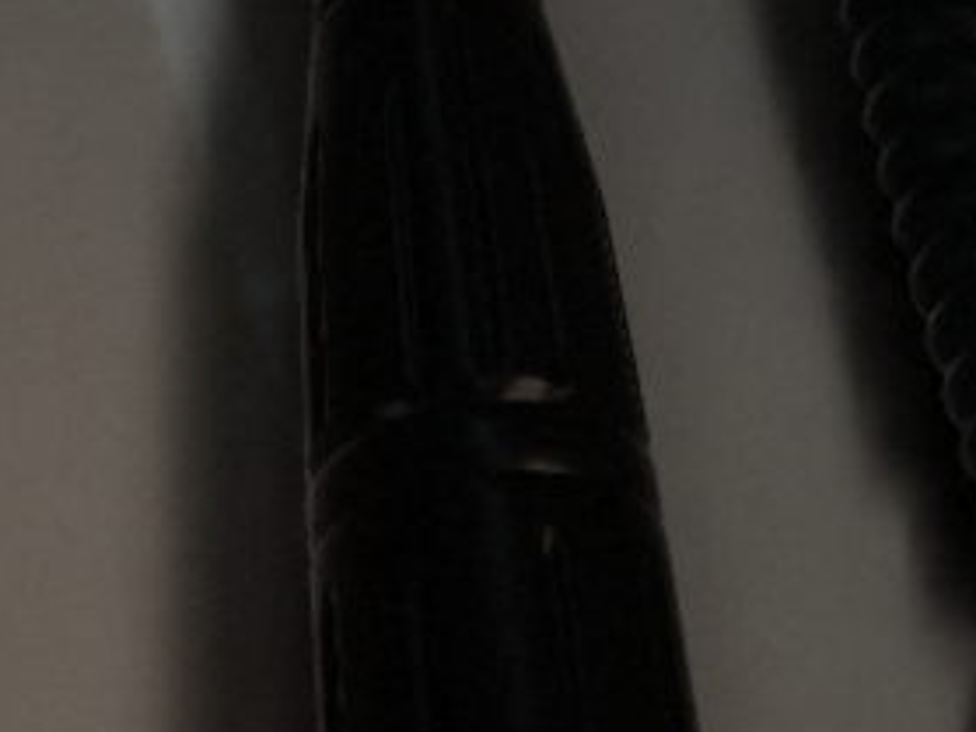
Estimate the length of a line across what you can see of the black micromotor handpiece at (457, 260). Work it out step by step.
True size ≈ 2.1 cm
Edge pixels: (297, 270), (614, 252)
Apparent size = sqrt((614 - 297)^2 + (270 - 252)^2) = 318 px
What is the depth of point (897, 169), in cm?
17.2
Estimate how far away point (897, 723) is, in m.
0.16
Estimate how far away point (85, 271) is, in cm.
17.6
